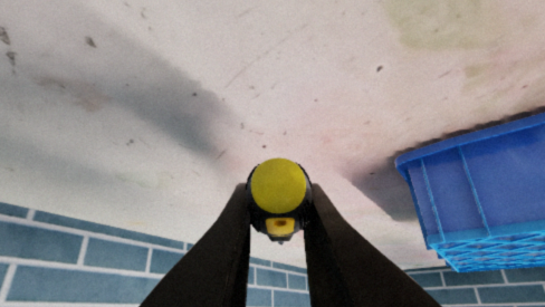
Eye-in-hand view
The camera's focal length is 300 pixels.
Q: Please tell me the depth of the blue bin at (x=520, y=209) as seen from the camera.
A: Around 161 mm.
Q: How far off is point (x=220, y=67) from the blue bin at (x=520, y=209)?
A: Around 174 mm.
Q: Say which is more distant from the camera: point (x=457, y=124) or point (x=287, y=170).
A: Point (x=457, y=124).
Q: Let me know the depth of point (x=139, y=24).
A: Around 113 mm.
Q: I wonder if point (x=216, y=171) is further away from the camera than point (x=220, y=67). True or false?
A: True.
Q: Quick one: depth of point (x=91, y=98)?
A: Around 149 mm.
